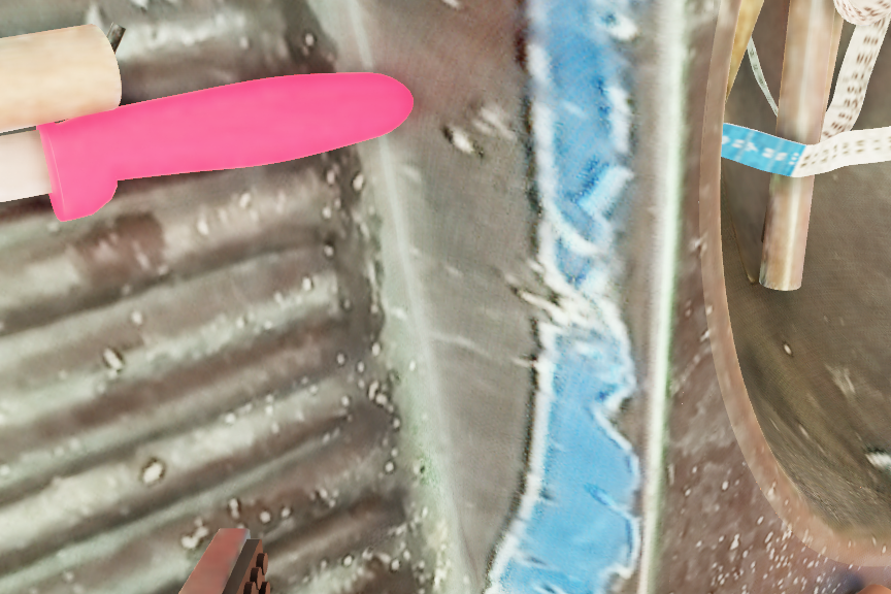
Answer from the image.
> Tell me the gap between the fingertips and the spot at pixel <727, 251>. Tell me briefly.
Estimated at 39.3 cm.
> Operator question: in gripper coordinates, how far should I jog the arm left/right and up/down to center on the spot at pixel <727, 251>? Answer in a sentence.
Move 8.9 cm right and 5.7 cm down.
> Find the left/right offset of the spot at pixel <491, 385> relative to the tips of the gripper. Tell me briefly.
Approximately 1.9 cm left.
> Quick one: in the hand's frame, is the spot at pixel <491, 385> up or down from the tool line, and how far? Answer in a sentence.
Go 3.3 cm down.
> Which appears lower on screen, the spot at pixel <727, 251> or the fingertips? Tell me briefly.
The fingertips are lower in the picture.
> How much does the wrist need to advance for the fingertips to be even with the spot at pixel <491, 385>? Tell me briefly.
Roughly 14.8 cm ahead of the tips.
